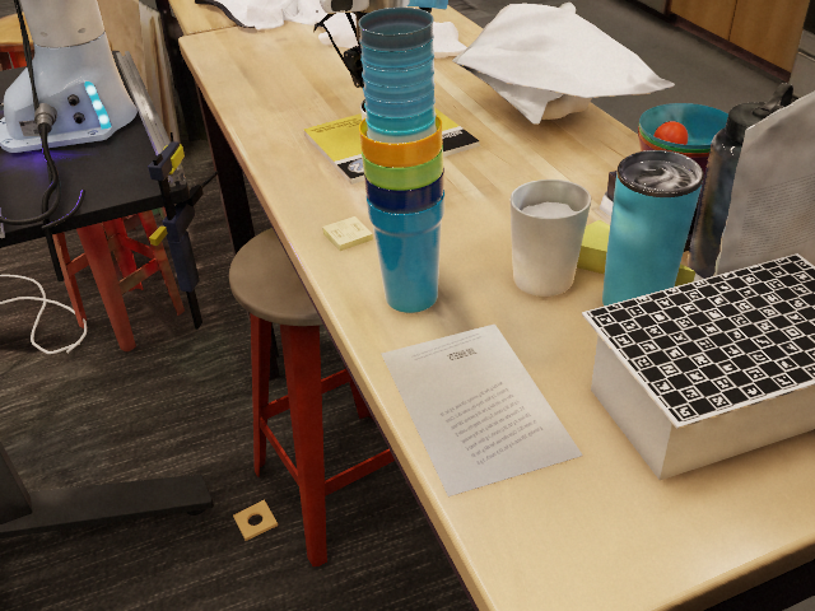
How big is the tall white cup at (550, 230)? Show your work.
Real span: about 14.0 cm
Edges: (550, 179), (550, 296)
Span in pixels = 296 - 179 = 117 px
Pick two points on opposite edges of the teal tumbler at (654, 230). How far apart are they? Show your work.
Real span: about 8.1 cm
Edges: (610, 225), (687, 235)
Span in pixels = sqrt((687 - 610)^2 + (235 - 225)^2) = 78 px
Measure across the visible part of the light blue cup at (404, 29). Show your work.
Real span: about 7.0 cm
Edges: (359, 29), (432, 29)
Span in pixels = 432 - 359 = 73 px
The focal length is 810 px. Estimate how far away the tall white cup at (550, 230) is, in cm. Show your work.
Distance from the camera = focal length * real span / span in pixels = 810 * 14.0 / 117 = 96.9 cm
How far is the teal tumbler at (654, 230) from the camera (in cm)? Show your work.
Distance from the camera = focal length * real span / span in pixels = 810 * 8.1 / 78 = 84.1 cm
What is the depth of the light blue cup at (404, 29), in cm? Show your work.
Distance from the camera = focal length * real span / span in pixels = 810 * 7.0 / 73 = 77.7 cm
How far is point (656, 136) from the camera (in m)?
1.066
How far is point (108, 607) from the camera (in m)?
1.800
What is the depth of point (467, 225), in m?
1.111
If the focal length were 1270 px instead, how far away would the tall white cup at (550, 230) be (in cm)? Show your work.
Distance from the camera = focal length * real span / span in pixels = 1270 * 14.0 / 117 = 152.0 cm
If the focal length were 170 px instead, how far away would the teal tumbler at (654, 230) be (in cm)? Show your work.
Distance from the camera = focal length * real span / span in pixels = 170 * 8.1 / 78 = 17.7 cm
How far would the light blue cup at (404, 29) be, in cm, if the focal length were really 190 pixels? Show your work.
Distance from the camera = focal length * real span / span in pixels = 190 * 7.0 / 73 = 18.2 cm
